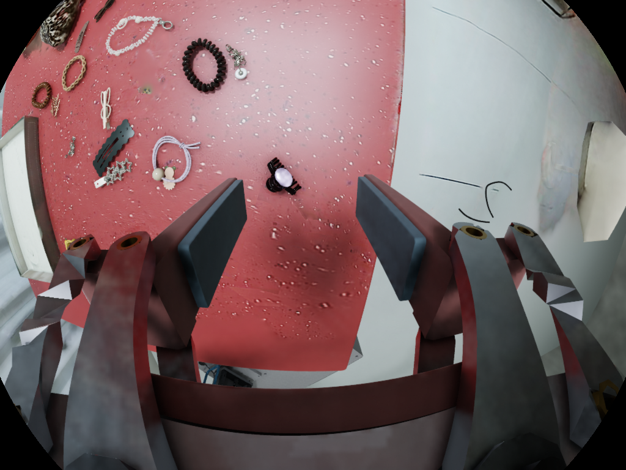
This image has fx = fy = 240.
Relative to my fingers, the purple hair tie at (169, 179) is on my left.
Relative to my fingers, the black coil hair tie at (194, 82) is on my left.
Relative to my fingers, the silver star hair clip at (106, 179) is on my left.
Relative to my fingers, the black scalloped snap clip at (118, 144) is on my left.
Relative to my fingers, the white bead strap is on my left.
